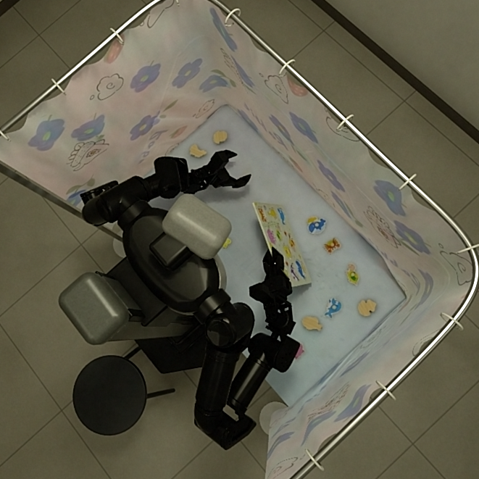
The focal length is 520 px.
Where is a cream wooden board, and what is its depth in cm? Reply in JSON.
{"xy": [294, 261], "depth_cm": 179.0}
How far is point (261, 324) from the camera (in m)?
1.87
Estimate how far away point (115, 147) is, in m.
1.65
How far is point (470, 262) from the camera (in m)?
1.07
